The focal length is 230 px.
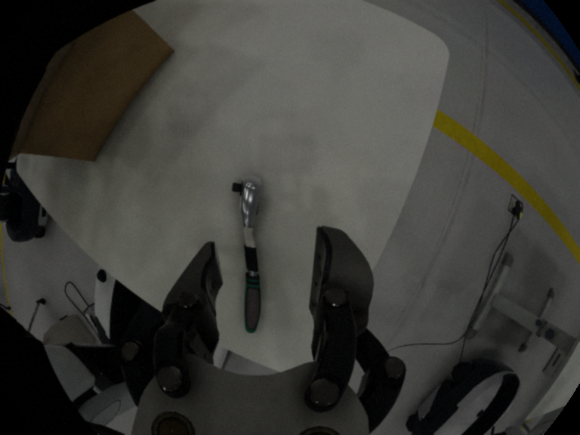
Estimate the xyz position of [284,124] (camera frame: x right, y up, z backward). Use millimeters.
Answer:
(-7, 114, -269)

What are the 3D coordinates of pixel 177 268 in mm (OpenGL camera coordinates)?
(-162, -73, -298)

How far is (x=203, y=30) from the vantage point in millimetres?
263

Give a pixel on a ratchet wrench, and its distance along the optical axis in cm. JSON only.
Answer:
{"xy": [251, 191], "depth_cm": 24.7}

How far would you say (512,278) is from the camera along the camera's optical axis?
2.760 ft

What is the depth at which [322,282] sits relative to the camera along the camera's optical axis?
8.3 centimetres

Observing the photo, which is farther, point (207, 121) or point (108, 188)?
point (108, 188)

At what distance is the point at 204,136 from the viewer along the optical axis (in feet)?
0.912

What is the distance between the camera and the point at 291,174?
0.273 meters

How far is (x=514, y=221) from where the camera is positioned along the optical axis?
819mm

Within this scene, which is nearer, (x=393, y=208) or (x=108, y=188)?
(x=393, y=208)

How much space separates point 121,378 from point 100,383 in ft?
0.288

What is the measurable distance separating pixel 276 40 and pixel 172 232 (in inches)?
12.17

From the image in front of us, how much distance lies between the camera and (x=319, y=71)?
25.8cm

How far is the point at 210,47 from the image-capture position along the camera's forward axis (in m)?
0.265

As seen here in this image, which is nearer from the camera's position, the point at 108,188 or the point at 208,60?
the point at 208,60

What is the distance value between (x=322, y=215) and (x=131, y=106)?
1.143 ft

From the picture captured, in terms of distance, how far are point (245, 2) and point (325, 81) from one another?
0.694ft
